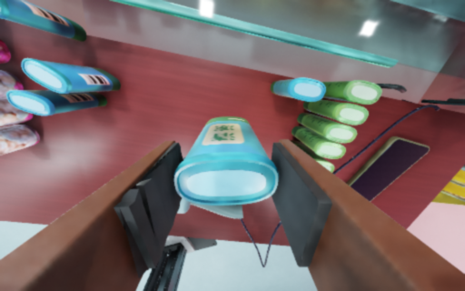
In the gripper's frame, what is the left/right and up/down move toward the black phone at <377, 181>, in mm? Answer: Right: 299 mm / down: 142 mm.
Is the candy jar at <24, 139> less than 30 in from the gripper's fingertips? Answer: Yep.
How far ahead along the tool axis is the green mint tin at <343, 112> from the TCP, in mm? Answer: Around 100 mm.
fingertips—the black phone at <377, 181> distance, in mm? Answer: Around 371 mm.
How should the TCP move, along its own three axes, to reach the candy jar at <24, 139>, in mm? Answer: Left: 323 mm / down: 42 mm / forward: 152 mm.
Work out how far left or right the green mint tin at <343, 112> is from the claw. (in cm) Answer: Right: 13.1 cm.
